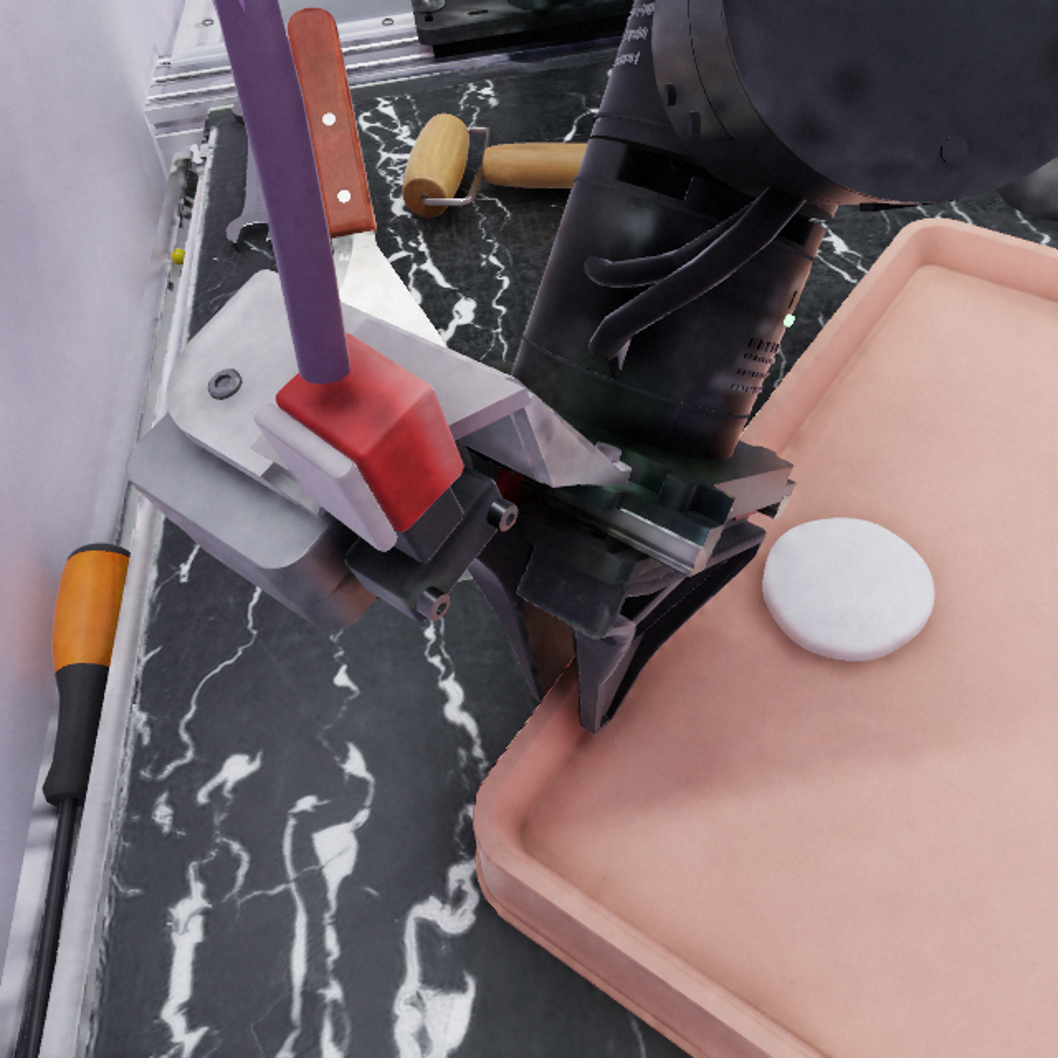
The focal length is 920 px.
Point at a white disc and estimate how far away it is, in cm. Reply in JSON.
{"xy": [820, 562], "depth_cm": 31.2}
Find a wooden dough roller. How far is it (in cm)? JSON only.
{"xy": [427, 179], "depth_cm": 49.6}
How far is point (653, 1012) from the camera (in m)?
0.251
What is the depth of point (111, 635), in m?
0.373
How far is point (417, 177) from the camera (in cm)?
49.6
